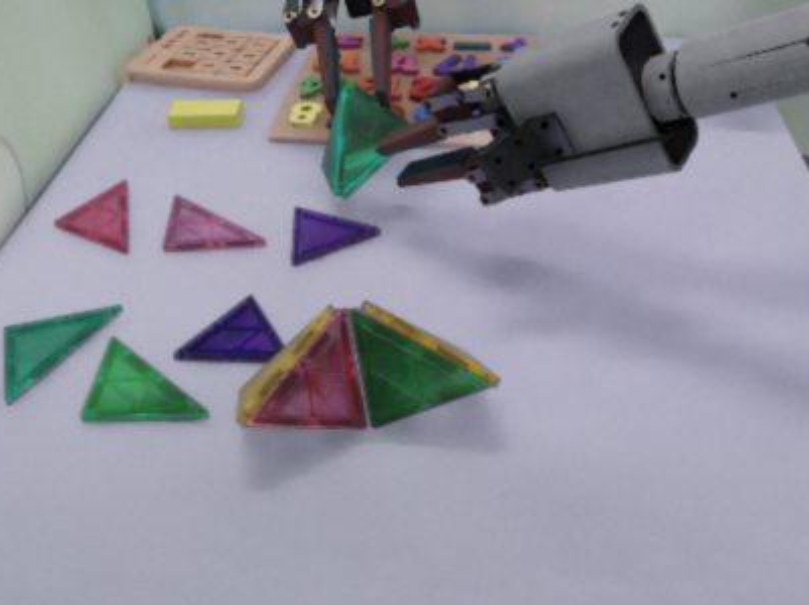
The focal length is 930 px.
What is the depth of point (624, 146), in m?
0.50
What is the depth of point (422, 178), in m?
0.62
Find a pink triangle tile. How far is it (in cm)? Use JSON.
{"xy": [327, 374], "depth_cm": 50.7}
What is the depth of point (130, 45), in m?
0.91
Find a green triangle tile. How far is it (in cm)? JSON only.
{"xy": [414, 370], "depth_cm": 50.6}
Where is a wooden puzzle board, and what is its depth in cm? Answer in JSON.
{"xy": [424, 67], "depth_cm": 88.8}
